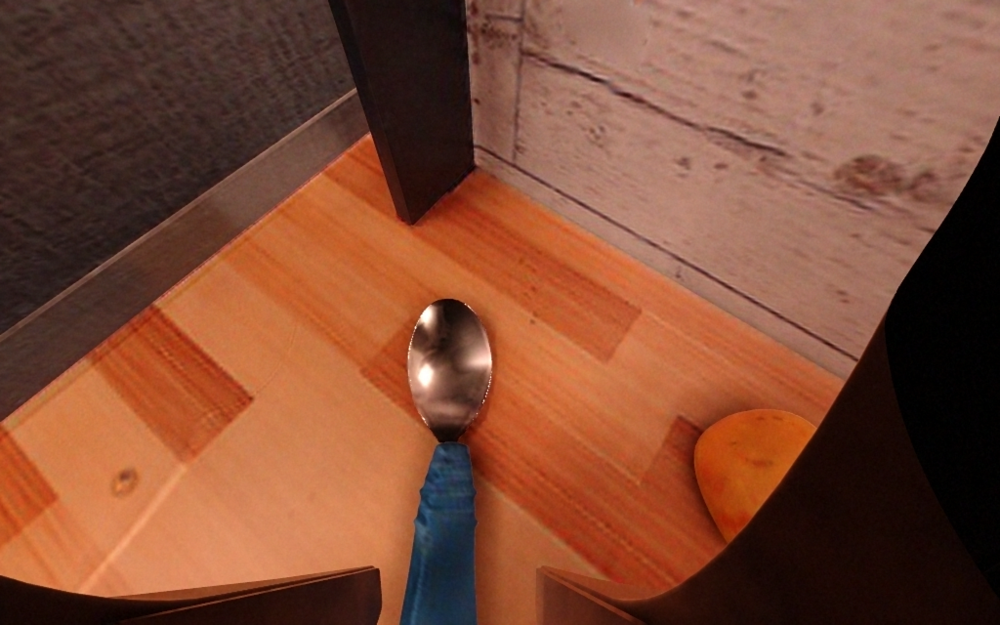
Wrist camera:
three-part fingertip move to the spoon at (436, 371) ... left 1.5 cm, up 3.1 cm, forward 6.2 cm
in-plane offset from the tool axis to the spot at (274, 47) ... left 9.1 cm, up 16.5 cm
jaw alignment to the spot at (752, 168) ... right 8.3 cm, up 10.2 cm
